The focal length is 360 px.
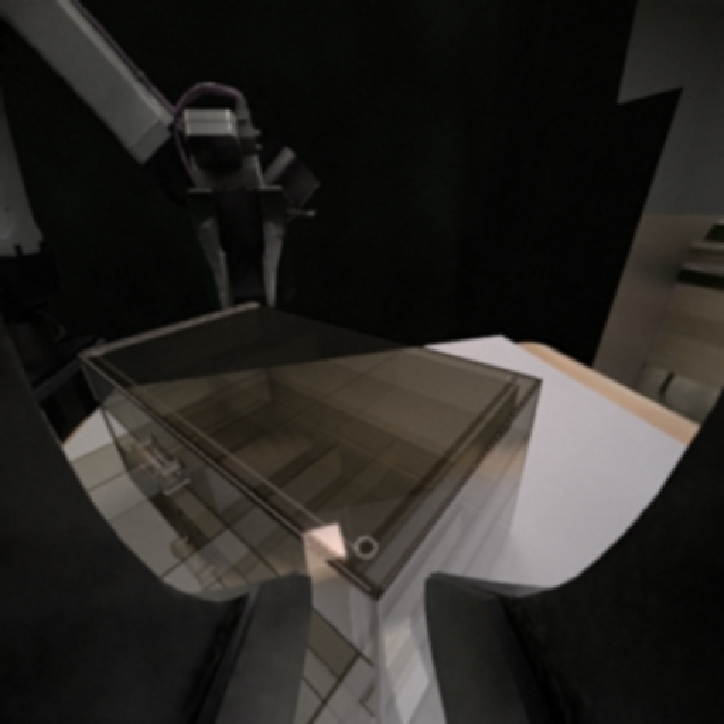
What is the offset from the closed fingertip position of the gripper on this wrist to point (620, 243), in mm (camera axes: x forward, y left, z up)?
(732, -605, 337)

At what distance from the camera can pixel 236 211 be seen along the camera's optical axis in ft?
1.086

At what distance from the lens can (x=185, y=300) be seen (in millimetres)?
1399

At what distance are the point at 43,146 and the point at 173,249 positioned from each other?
475mm

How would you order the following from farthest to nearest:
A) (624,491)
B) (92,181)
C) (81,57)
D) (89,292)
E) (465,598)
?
(89,292) → (92,181) → (81,57) → (624,491) → (465,598)

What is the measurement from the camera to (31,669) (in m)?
0.021

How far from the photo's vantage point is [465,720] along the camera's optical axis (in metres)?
0.064

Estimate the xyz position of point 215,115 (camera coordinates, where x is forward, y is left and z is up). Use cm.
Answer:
(29.0, 11.9, 20.1)

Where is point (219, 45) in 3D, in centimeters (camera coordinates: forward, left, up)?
(111.1, 44.5, 98.9)

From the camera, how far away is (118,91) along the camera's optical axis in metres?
0.345

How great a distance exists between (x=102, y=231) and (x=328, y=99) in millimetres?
930

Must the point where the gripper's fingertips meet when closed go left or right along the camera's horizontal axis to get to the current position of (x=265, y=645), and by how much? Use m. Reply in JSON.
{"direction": "left", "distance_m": 0.017}

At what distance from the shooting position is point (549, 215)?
3.343 feet

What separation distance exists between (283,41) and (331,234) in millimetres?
569

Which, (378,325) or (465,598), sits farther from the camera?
(378,325)

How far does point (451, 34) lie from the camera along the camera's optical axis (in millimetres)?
1252

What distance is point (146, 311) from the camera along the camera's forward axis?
1.425m

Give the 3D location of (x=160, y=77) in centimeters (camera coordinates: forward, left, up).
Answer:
(111.4, 63.2, 89.4)

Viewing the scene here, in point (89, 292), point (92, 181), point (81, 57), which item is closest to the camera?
point (81, 57)

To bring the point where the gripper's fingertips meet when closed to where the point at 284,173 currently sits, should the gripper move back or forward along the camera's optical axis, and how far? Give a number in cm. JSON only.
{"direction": "forward", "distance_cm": 28.9}

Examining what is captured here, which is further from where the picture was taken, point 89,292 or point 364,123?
point 89,292

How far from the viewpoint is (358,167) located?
129.8 centimetres

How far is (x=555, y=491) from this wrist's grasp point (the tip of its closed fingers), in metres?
0.197

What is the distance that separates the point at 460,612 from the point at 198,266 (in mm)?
1496

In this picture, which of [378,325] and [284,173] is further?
[378,325]

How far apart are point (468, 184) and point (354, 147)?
0.540 m

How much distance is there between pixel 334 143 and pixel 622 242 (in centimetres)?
94.9
